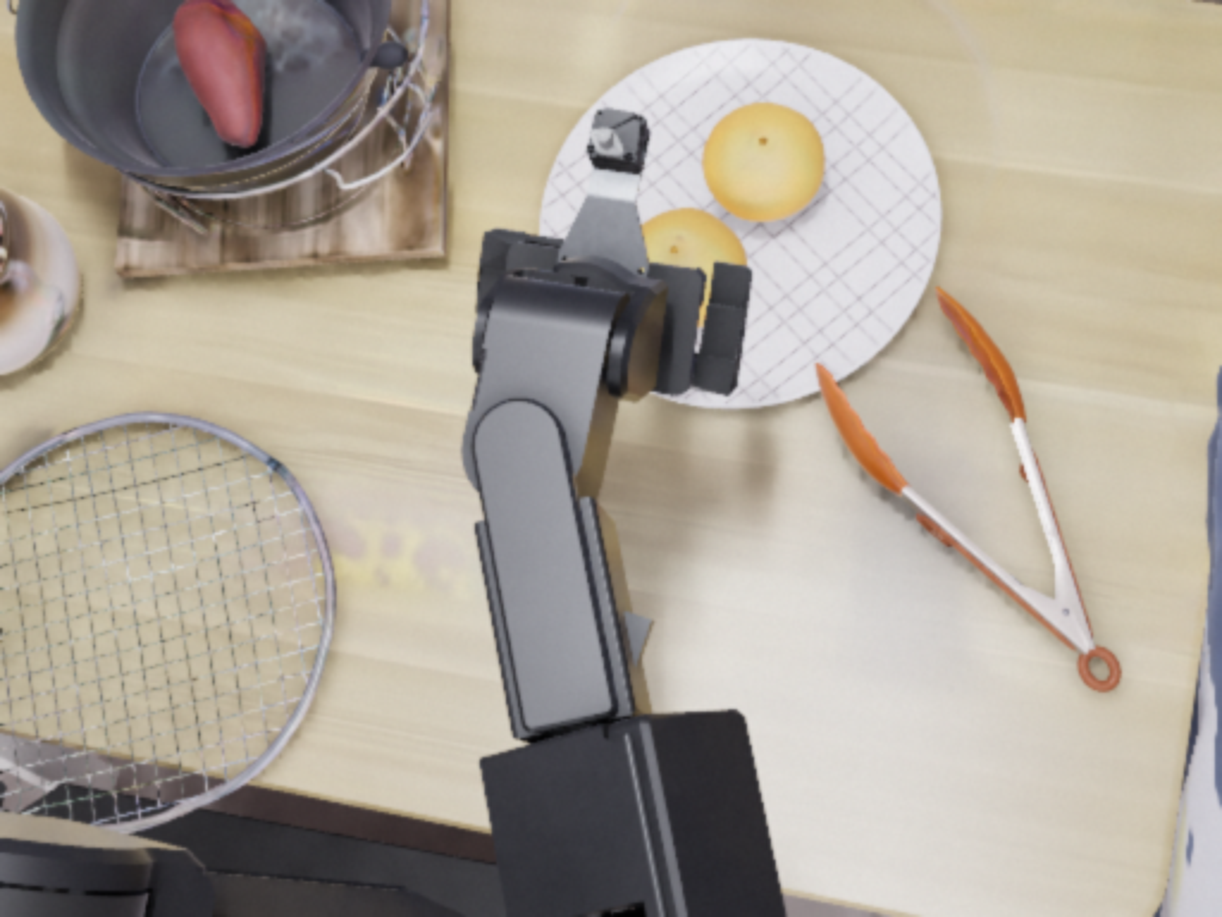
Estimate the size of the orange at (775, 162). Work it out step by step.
Physical span ≈ 7.6 cm
Opposite edges: (701, 162), (825, 162)
Span in pixels = 825 − 701 = 124 px
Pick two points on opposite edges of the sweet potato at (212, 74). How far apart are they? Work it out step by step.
Physical span ≈ 5.0 cm
Opposite edges: (184, 74), (264, 74)
Span in pixels = 264 − 184 = 80 px
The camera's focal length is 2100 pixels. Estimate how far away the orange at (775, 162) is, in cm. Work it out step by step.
Distance from the camera = focal length × physical span / span in pixels = 2100 × 7.6 / 124 = 128.7 cm
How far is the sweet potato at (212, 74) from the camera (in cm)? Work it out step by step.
Distance from the camera = focal length × physical span / span in pixels = 2100 × 5.0 / 80 = 131.2 cm
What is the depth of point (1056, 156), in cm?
131.5
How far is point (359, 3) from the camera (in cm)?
130.9
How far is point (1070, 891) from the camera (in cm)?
116.8
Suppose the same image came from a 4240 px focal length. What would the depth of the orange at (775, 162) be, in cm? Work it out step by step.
Distance from the camera = focal length × physical span / span in pixels = 4240 × 7.6 / 124 = 259.9 cm
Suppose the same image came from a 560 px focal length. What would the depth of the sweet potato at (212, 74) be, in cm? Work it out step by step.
Distance from the camera = focal length × physical span / span in pixels = 560 × 5.0 / 80 = 35.0 cm
